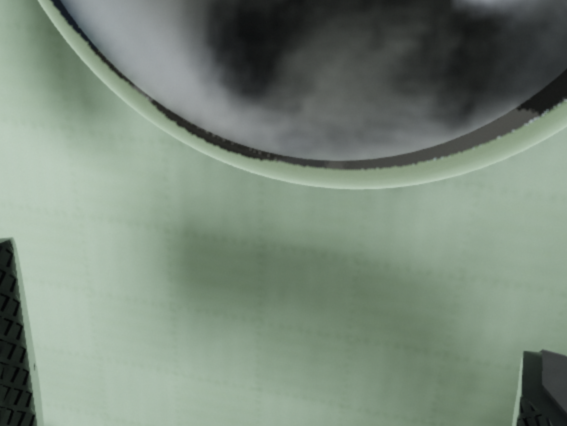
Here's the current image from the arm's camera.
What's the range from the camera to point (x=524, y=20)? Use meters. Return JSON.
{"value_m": 0.087}
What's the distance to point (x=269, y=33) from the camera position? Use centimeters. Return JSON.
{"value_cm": 9.3}
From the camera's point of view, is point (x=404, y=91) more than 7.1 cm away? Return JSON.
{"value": true}
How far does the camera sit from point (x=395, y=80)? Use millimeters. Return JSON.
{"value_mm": 94}
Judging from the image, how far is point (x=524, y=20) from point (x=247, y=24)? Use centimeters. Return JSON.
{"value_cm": 3.4}
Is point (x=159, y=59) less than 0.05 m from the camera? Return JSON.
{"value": false}
